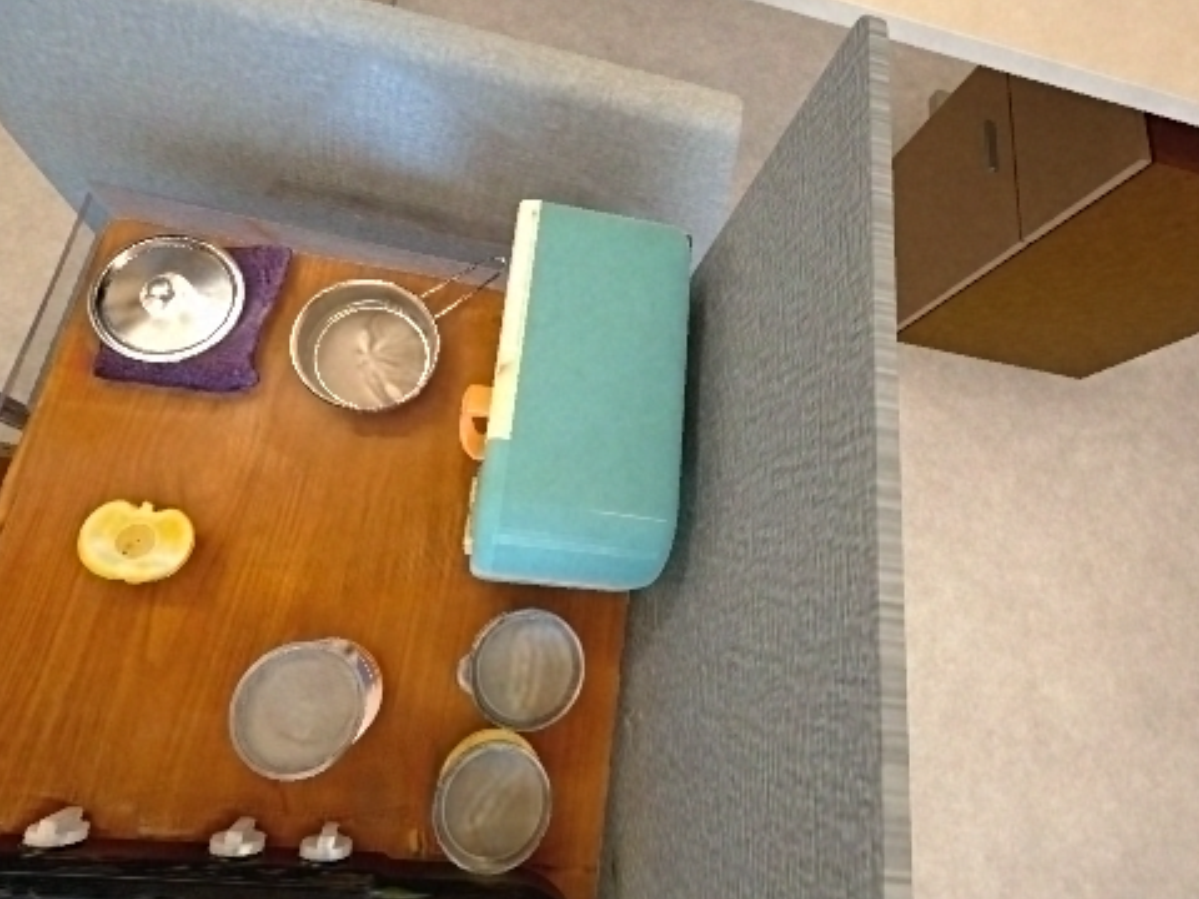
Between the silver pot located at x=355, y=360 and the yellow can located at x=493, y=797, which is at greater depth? the silver pot
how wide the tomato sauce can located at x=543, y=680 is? about 6.6cm
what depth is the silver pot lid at about 48.0cm
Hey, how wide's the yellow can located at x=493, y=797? about 6.7cm
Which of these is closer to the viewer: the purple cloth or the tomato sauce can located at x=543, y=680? the tomato sauce can
